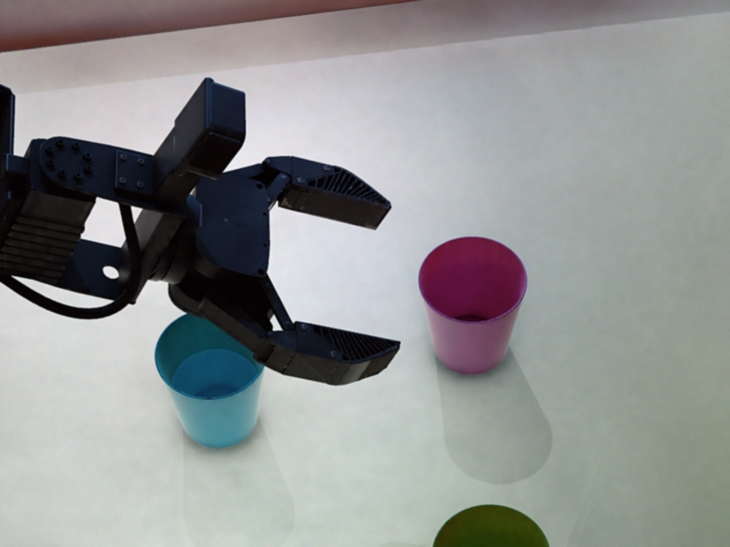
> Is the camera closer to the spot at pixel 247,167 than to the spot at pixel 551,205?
Yep
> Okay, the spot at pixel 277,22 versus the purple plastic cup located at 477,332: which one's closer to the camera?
The purple plastic cup located at 477,332
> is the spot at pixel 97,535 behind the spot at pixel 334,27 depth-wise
Nope
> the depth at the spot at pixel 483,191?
About 1.59 meters
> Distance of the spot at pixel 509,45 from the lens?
About 1.68 meters
